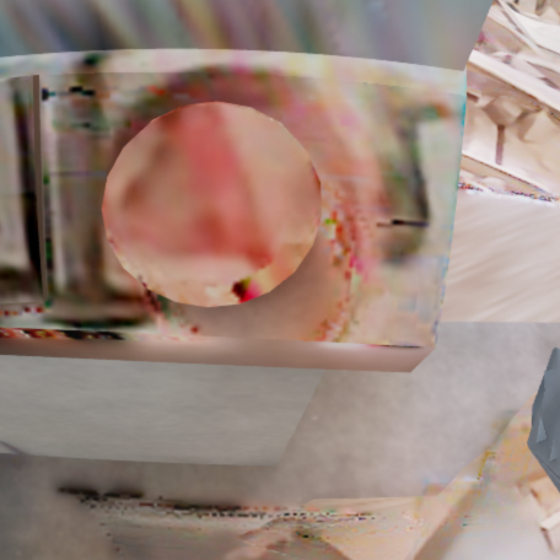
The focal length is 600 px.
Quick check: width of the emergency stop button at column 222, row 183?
2.1 inches
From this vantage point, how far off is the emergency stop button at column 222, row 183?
5.2 inches
